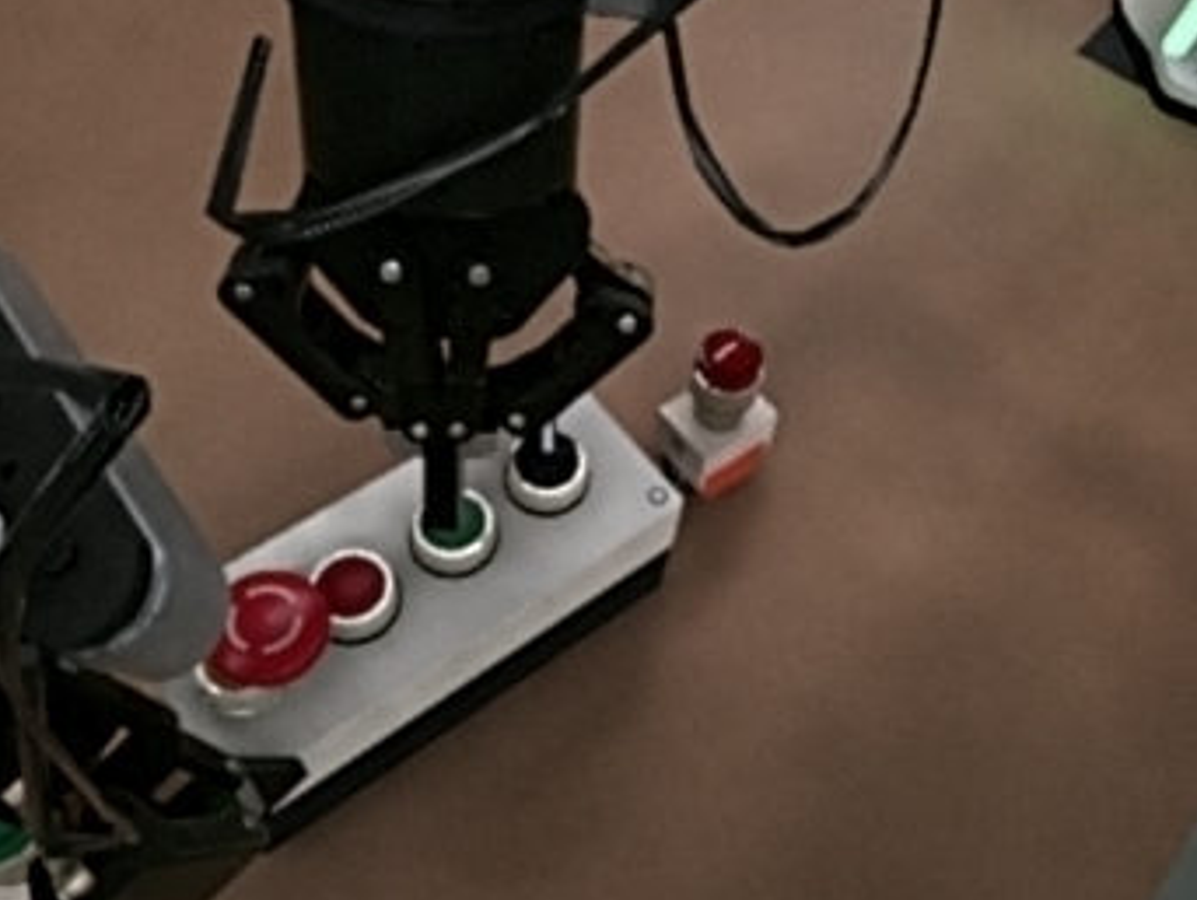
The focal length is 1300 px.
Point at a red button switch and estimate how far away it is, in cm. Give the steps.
Position in the image: (687, 435)
Edges: (686, 392), (766, 445)
Span in pixels = sqrt((766 - 686)^2 + (445 - 392)^2) = 96 px
Real span: about 4.1 cm
Distance = focal length * real span / span in pixels = 1300 * 4.1 / 96 = 55.5 cm
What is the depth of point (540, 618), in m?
0.453
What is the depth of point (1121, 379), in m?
0.599
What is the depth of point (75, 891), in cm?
29.7
